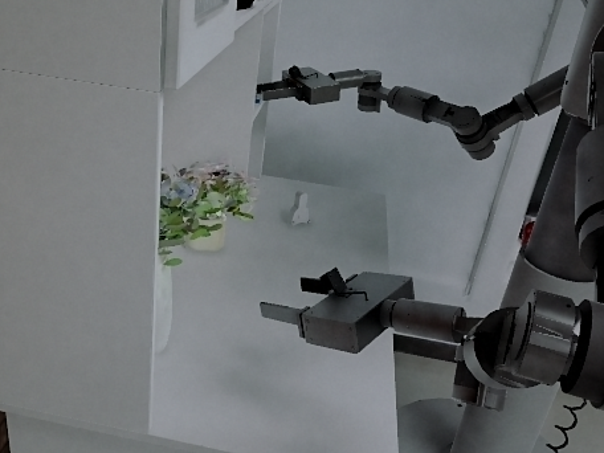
Query: What's the z-distance of the point at <523, 236> from the camera?
Result: Looks like 91.6 inches.
Query: Which is the closer of the two, the point at <121, 447> or the point at <191, 4>?
Result: The point at <191, 4>, by the look of it.
Query: Tell me how far into the scene the point at <453, 331> sits, measured from the camera.
Result: Close to 30.4 inches.
Query: Farther one, the point at <125, 4> or the point at <61, 445>?
Result: That would be the point at <61, 445>.
Query: Looking at this photo, what's the depth of the point at <162, 303>?
Result: That's 37.9 inches.
